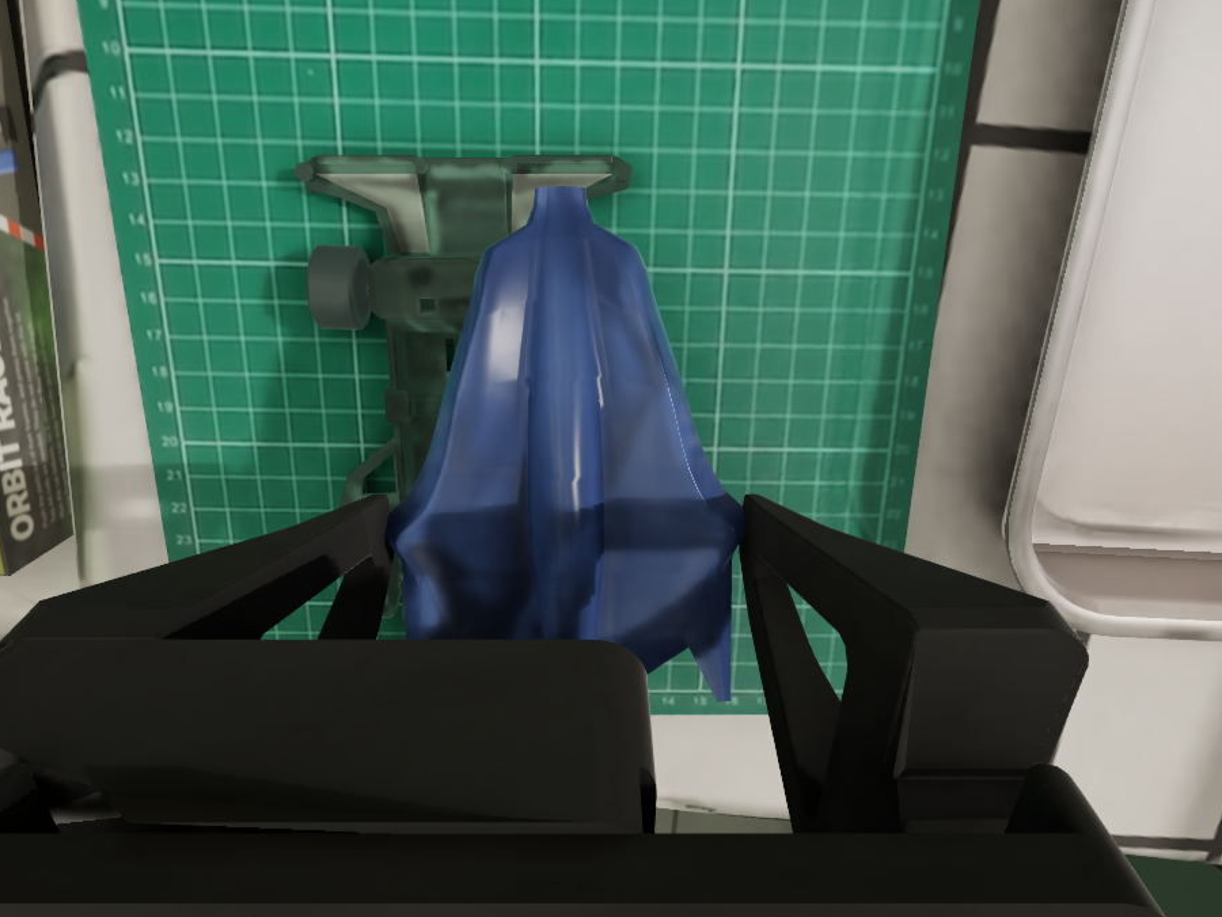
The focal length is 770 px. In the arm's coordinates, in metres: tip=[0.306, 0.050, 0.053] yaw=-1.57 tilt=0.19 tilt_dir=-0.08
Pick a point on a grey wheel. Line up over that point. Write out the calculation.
Grey wheel: at (341, 295)
Going straight down, the gripper lands at: (569, 444)
Offset right in the image ≈ -0.055 m
Offset up in the image ≈ 0.043 m
Image right, in the arm's axes = (cos(yaw), sin(yaw)) = (cos(-1.57), sin(-1.57)) = (0.001, -1.000)
Image up, in the arm's axes = (-sin(yaw), cos(yaw)) = (1.000, 0.001)
Move = offset right × image right + offset up × image up = -0.055 × (0.001, -1.000) + 0.043 × (1.000, 0.001) = (0.043, 0.055) m
Goal = tip + move = (0.306, 0.050) + (0.043, 0.055) = (0.349, 0.105) m
Length of the move = √(0.043² + 0.055²) = 0.070 m
Lined up already (within 0.02 m)? 0.070 ≥ 0.02, so no
